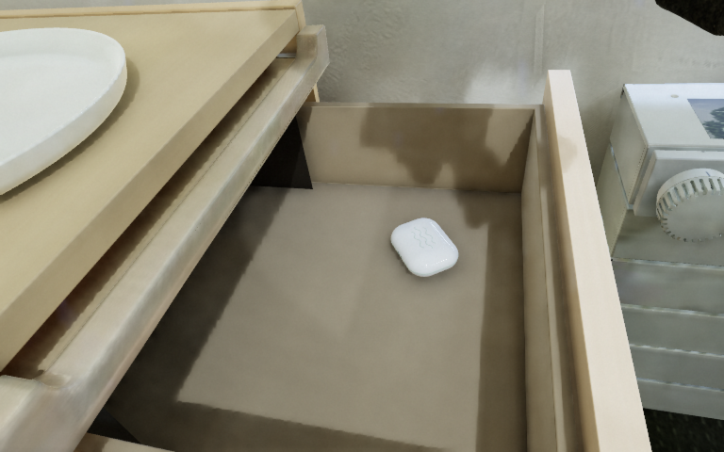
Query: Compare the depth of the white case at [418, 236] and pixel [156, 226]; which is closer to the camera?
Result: Pixel [156, 226]
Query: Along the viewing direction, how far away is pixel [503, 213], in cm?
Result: 43.7 cm
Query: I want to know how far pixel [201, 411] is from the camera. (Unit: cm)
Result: 32.5 cm
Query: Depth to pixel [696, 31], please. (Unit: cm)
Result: 45.1 cm
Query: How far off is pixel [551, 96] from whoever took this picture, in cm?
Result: 36.8 cm
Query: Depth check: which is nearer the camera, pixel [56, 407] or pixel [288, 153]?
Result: Pixel [56, 407]
